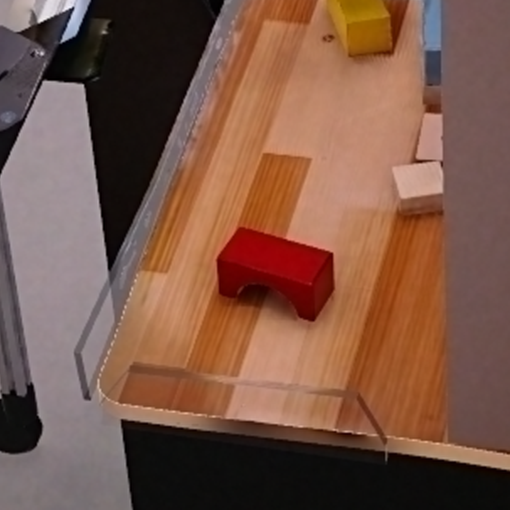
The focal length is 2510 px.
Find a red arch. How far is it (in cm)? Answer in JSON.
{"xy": [241, 253], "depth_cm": 143.0}
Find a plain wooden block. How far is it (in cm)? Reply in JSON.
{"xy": [419, 179], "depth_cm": 149.1}
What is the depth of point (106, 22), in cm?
166.0
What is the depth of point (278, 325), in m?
1.42
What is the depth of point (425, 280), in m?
1.44
